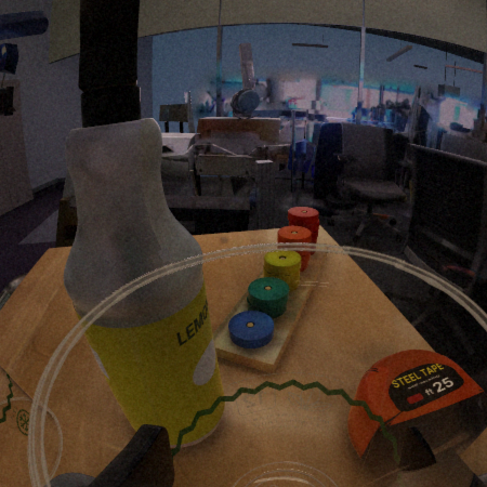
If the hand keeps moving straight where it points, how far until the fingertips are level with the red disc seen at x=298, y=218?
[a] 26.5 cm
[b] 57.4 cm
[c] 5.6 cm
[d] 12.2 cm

[a] 26.5 cm

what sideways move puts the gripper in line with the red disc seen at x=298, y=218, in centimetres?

1.6 cm right

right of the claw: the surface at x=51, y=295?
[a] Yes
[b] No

[b] No

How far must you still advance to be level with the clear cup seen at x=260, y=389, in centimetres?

2.2 cm

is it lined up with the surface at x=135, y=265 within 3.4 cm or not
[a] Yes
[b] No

[b] No

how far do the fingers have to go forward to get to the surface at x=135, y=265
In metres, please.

0.023 m

